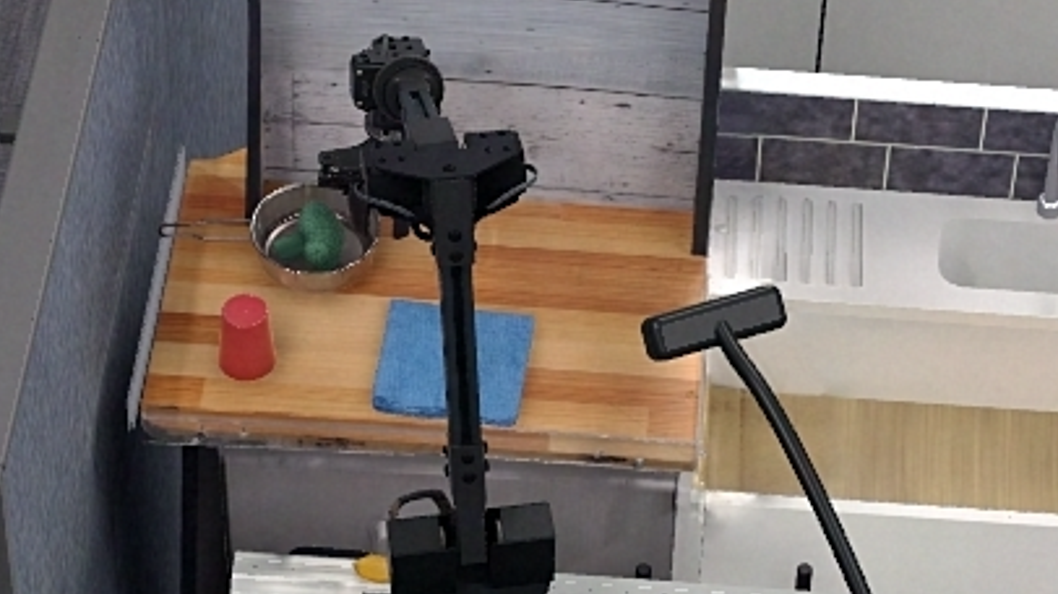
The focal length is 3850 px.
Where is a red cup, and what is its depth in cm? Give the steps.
Pixel: (238, 324)
Edges: (247, 295), (247, 379)
Span in the image = 379 − 295 = 84 px
True span ≈ 6.2 cm
Depth = focal length × true span / span in the image = 3850 × 6.2 / 84 = 284.2 cm
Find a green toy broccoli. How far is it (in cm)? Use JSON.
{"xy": [324, 227], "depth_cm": 283.4}
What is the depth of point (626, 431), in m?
2.773
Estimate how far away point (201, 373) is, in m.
2.782
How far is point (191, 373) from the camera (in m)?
2.782
